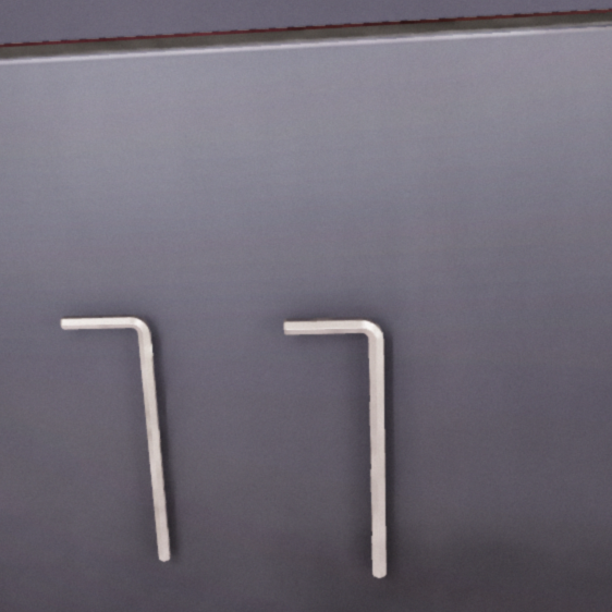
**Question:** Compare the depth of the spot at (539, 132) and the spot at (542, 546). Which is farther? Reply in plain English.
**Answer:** The spot at (542, 546) sits farther back.

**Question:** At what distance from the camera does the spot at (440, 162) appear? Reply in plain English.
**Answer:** 182 millimetres, roughly.

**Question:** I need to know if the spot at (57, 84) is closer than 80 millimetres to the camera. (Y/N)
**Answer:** N.

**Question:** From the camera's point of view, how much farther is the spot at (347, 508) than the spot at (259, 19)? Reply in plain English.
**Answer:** Roughly 38 millimetres.

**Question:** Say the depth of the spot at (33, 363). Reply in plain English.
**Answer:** About 199 millimetres.

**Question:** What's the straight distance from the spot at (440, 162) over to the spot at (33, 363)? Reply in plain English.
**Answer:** Close to 89 millimetres.

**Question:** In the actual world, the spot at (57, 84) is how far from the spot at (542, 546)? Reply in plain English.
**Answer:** About 136 millimetres.

